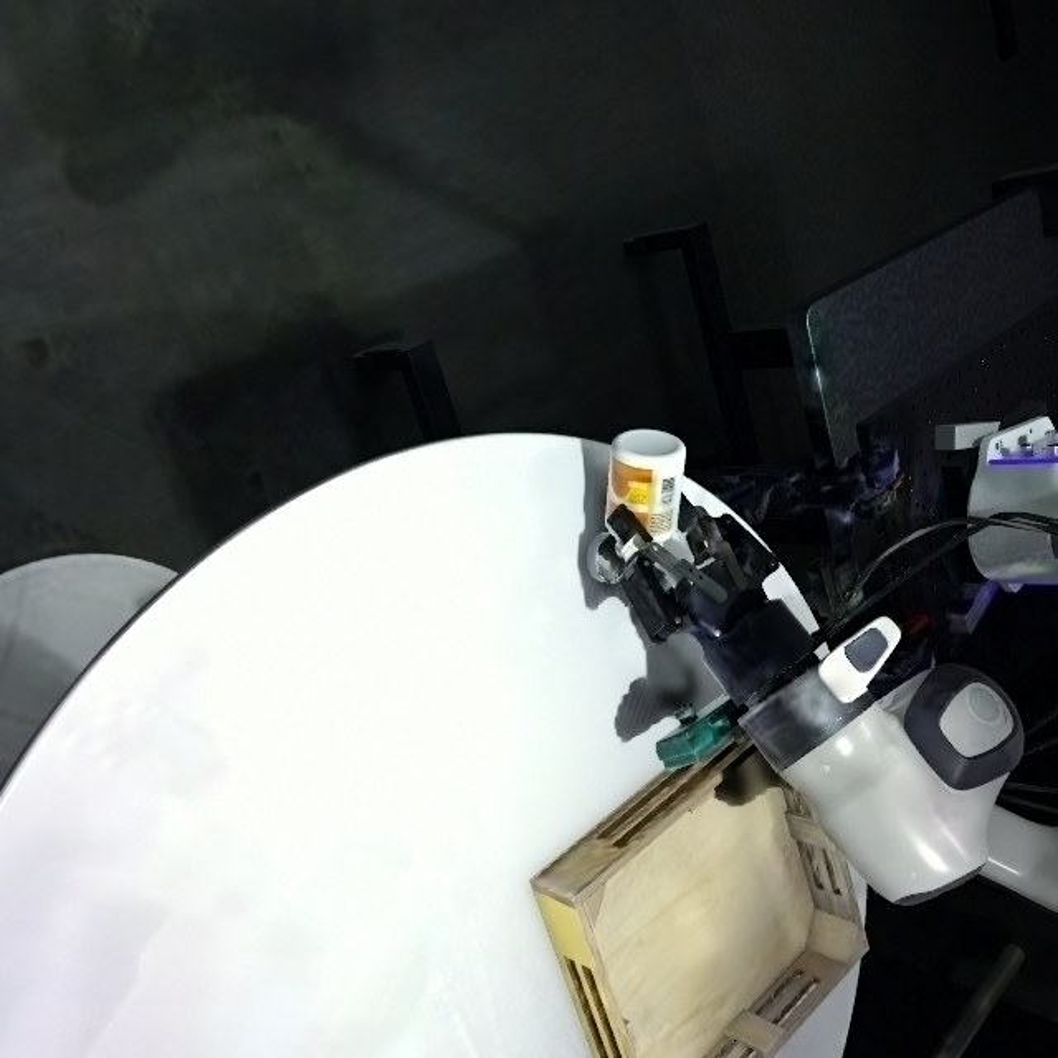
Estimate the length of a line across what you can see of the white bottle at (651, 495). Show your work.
Actual size ≈ 5.5 cm
Endpoints: (608, 492), (680, 498)
Size in the image = sqrt((680 - 608)^2 + (498 - 492)^2) = 72 px
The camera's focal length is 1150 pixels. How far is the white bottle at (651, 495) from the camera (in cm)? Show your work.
Distance from the camera = focal length * actual size / size in the image = 1150 * 5.5 / 72 = 87.8 cm
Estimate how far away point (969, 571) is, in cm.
129.9
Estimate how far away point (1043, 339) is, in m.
1.411
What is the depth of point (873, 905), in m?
1.973
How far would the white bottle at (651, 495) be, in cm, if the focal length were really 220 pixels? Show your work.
Distance from the camera = focal length * actual size / size in the image = 220 * 5.5 / 72 = 16.8 cm
